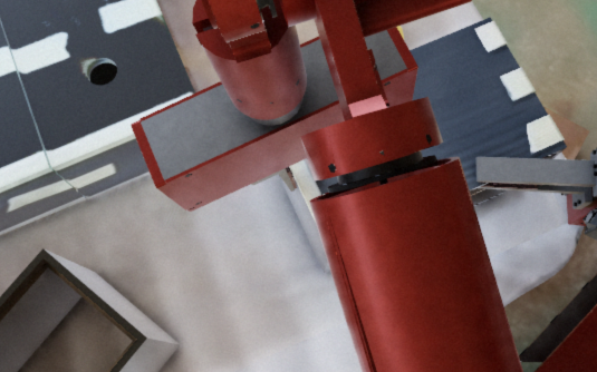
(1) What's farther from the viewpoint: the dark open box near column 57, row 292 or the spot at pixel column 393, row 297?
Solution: the dark open box near column 57, row 292
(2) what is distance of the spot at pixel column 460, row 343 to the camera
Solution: roughly 0.239 meters
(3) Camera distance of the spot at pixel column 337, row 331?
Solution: roughly 0.641 meters
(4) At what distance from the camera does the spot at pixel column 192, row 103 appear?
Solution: roughly 0.395 meters
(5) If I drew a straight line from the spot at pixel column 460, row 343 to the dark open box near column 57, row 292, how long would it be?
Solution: roughly 0.435 meters
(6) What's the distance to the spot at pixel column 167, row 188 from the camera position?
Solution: roughly 0.395 meters
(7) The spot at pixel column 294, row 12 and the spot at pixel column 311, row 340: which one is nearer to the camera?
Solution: the spot at pixel column 294, row 12
